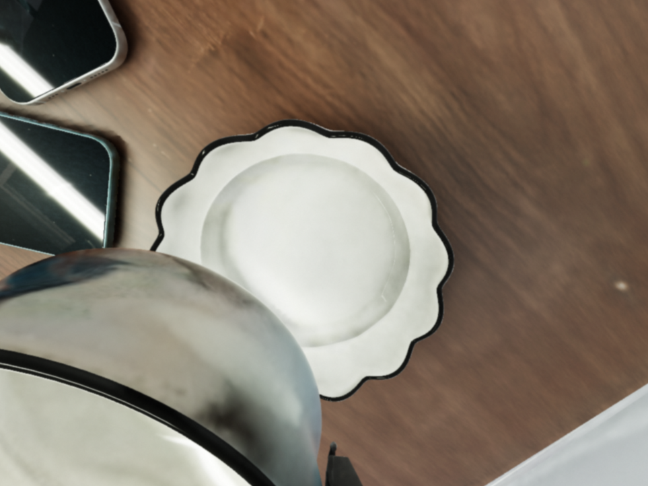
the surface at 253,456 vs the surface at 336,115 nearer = The surface at 253,456
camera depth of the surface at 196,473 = 12.4 cm
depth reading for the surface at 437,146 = 18.0 cm
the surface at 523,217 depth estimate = 19.1 cm
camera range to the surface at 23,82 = 16.9 cm
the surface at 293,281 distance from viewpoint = 20.2 cm
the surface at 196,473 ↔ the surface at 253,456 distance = 9.3 cm
